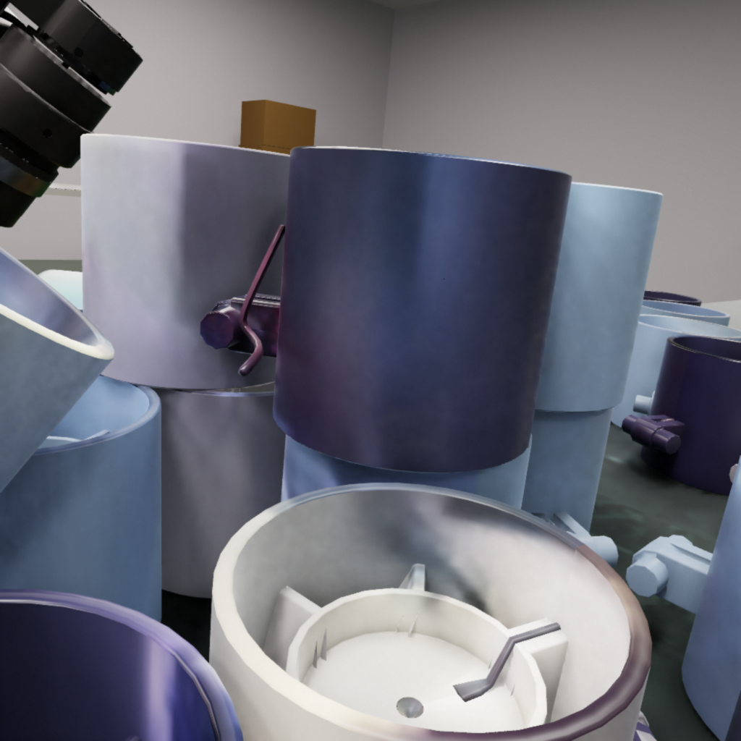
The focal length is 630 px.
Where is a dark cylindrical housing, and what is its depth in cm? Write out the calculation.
Location: (388, 351)
Endpoints: (352, 463), (402, 150)
Span in pixels = sqrt((402 - 352)^2 + (463 - 150)^2) = 317 px
Real span ≈ 5.5 cm
Depth = focal length * real span / span in pixels = 630 * 5.5 / 317 = 10.9 cm
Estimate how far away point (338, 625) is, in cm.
10.0
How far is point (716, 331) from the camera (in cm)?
33.6
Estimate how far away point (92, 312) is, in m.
0.15
